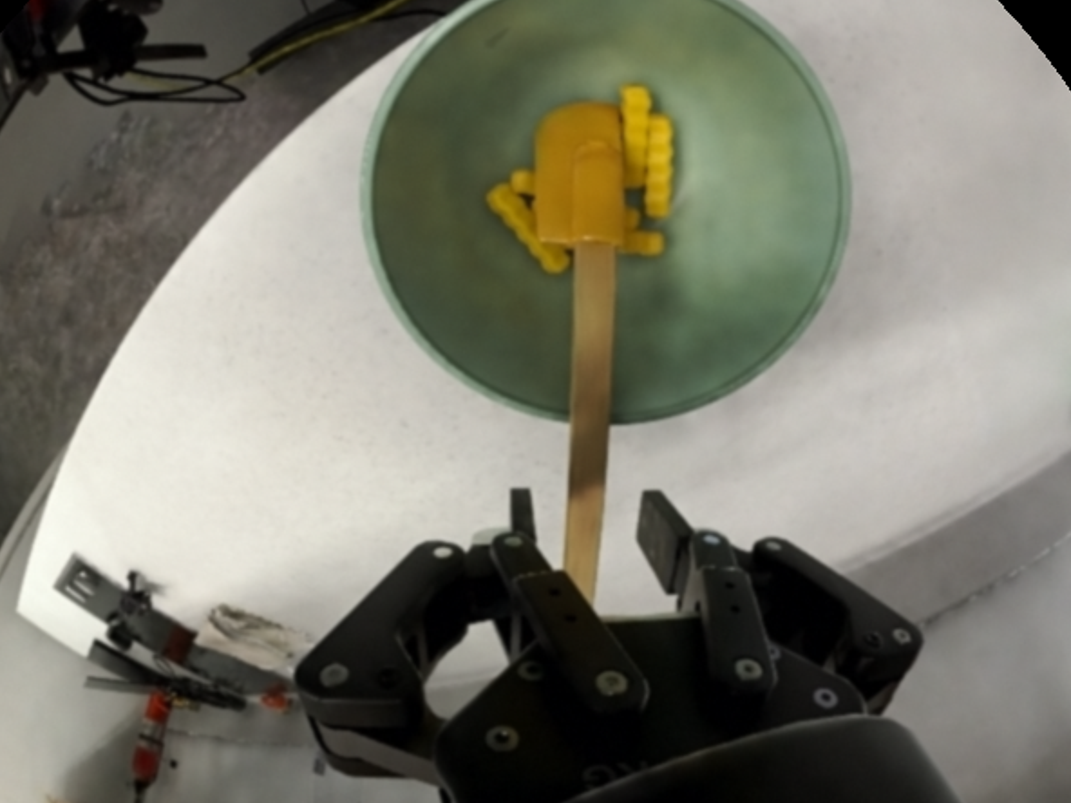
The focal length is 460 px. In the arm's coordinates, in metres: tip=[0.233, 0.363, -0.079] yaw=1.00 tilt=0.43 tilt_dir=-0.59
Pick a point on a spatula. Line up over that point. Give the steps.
Spatula: at (570, 145)
Where the gripper would land: (580, 485)
Error right in the image ≈ -0.006 m
Error up in the image ≈ 0.113 m
Image right, in the arm's axes = (cos(yaw), sin(yaw)) = (cos(1.00), sin(1.00)) = (0.540, 0.841)
Image up, in the arm's axes = (-sin(yaw), cos(yaw)) = (-0.841, 0.540)
Move = error right × image right + error up × image up = -0.006 × (0.540, 0.841) + 0.113 × (-0.841, 0.540) = (-0.098, 0.056) m
Target = tip + move = (0.233, 0.363) + (-0.098, 0.056) = (0.135, 0.419) m
Distance to move = √((-0.098)² + 0.056²) = 0.113 m
Lined up before the move (within 0.02 m)? 0.113 ≥ 0.02, so no
